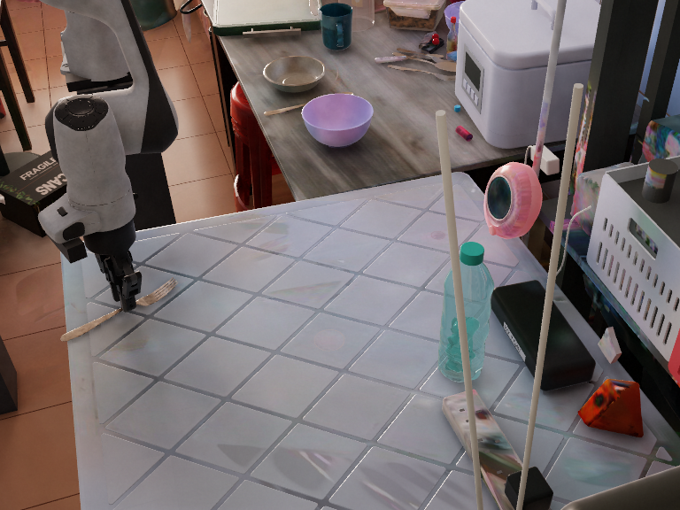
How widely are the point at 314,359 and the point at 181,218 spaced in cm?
166.7

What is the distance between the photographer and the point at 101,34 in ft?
5.454

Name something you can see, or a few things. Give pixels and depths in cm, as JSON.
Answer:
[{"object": "dark teal mug", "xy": [338, 38], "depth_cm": 199.6}, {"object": "white basket", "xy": [641, 234], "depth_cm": 113.5}, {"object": "light purple bowl", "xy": [346, 124], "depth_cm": 177.0}]

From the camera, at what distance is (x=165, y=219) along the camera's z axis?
196.3 cm

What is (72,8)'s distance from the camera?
46.48 inches

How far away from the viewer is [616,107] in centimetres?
136.9

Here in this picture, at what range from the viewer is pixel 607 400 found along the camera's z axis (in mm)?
1092

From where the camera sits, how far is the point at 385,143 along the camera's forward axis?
1.727 metres

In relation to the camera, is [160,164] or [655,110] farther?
[160,164]

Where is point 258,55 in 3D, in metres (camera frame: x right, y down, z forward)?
(-0.204, -0.499, 2.057)

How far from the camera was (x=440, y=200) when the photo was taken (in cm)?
156.8

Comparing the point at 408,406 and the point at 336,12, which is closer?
the point at 408,406

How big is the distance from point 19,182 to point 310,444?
200.3 cm

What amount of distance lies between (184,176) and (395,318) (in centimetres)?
184.6

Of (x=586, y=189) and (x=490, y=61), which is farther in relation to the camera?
(x=490, y=61)

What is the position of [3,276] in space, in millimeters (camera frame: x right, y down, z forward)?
(-1051, 68, 2613)

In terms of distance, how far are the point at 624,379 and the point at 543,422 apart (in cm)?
15.9

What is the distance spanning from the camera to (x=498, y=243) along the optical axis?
145.9 cm
